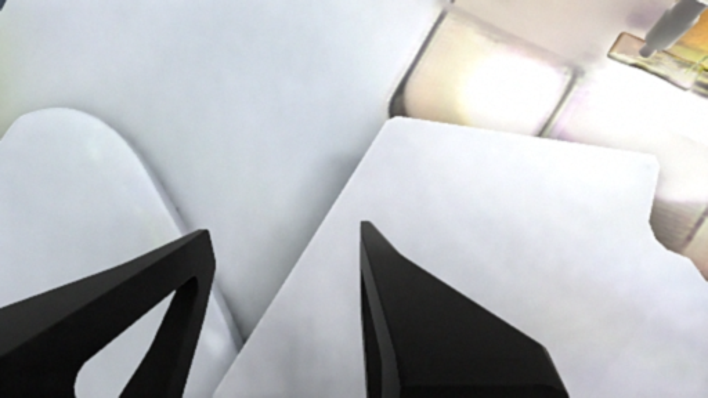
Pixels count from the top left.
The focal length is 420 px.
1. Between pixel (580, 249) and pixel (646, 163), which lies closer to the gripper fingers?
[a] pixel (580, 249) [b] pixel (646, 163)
[a]
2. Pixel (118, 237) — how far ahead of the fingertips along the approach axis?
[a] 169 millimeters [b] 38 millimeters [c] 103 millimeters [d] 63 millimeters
[d]
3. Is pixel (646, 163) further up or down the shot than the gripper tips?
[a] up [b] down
[a]
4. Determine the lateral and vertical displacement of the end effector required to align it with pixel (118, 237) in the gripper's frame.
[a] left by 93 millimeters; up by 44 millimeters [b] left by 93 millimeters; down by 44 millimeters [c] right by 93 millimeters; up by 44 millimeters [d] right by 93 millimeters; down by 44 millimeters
[b]
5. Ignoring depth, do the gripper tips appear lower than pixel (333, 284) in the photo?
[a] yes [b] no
[b]
